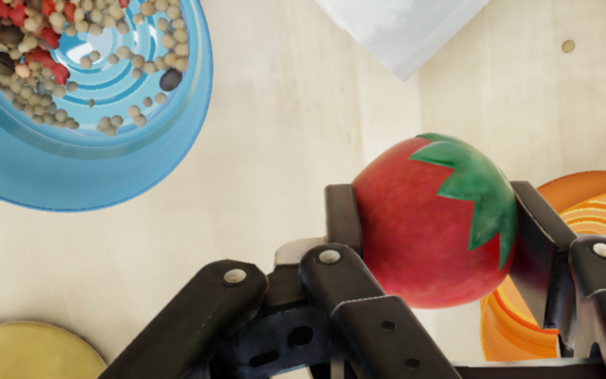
Prompt: Pixel (259, 35) is how far from the camera?
Options: 25.7 cm | 12.3 cm | 53.8 cm | 112.3 cm
Response: 25.7 cm

Prompt: Compute the depth of pixel (379, 162) in camera coordinates.
Options: 49.4 cm | 15.5 cm | 27.7 cm | 88.1 cm
Response: 15.5 cm

Prompt: is pixel (230, 303) further away than 4 cm from cam
Options: Yes | No
Response: Yes

Prompt: What's the distance to pixel (230, 251) from the camera position?
Options: 30.0 cm | 53.5 cm
Response: 30.0 cm

Prompt: Say which is more distant from the camera: pixel (514, 227) or pixel (319, 24).
Options: pixel (319, 24) | pixel (514, 227)
Response: pixel (319, 24)

